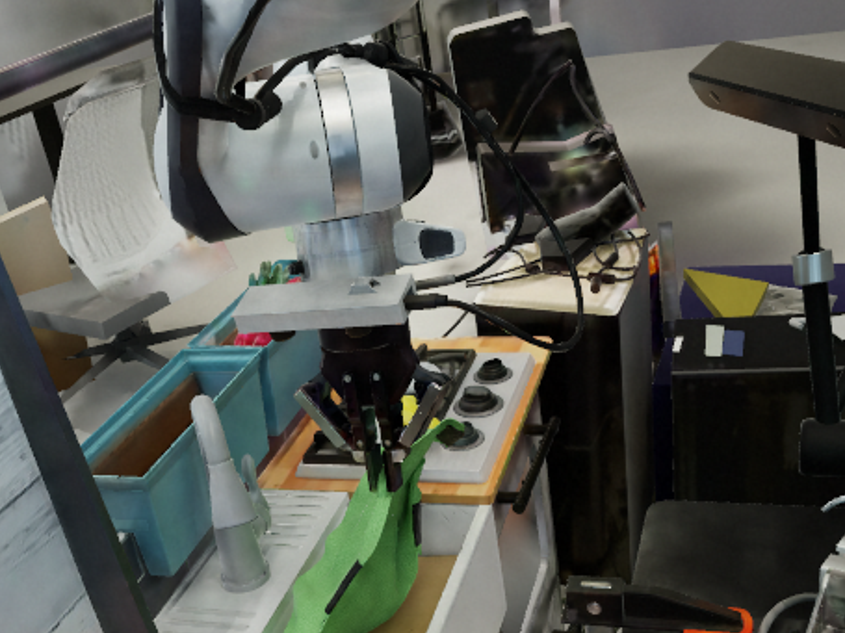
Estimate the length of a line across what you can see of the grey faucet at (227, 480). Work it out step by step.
Physical span ≈ 11.3 cm
Edges: (211, 399), (237, 527)
Span in pixels = √((237 - 211)² + (527 - 399)²) = 131 px
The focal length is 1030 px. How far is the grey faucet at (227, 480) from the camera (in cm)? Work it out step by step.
Depth = focal length · physical span / span in pixels = 1030 · 11.3 / 131 = 88.8 cm
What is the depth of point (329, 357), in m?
0.832
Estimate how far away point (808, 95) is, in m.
0.547
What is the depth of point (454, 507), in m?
1.095
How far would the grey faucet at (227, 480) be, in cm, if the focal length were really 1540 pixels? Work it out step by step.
Depth = focal length · physical span / span in pixels = 1540 · 11.3 / 131 = 132.8 cm
